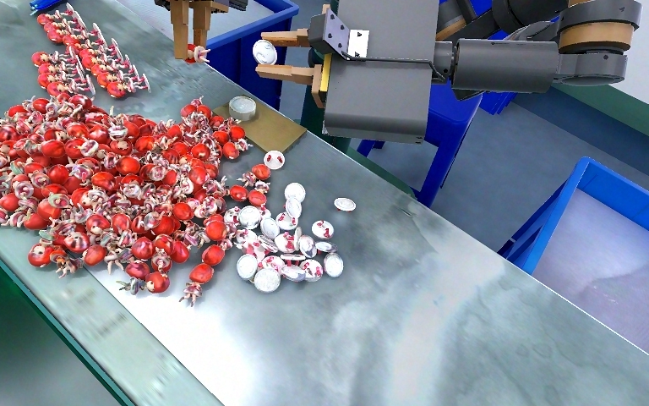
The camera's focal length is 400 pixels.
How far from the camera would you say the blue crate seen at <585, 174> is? 92.5 cm
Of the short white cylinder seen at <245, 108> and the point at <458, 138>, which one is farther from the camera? the point at <458, 138>
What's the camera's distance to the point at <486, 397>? 36.5 cm
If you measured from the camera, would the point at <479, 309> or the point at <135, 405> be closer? the point at <135, 405>
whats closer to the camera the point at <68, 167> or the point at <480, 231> the point at <68, 167>
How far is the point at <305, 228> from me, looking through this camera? 44.7 cm
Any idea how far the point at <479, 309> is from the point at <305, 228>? 20.6 cm
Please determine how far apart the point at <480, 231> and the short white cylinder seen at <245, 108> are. 123.2 cm
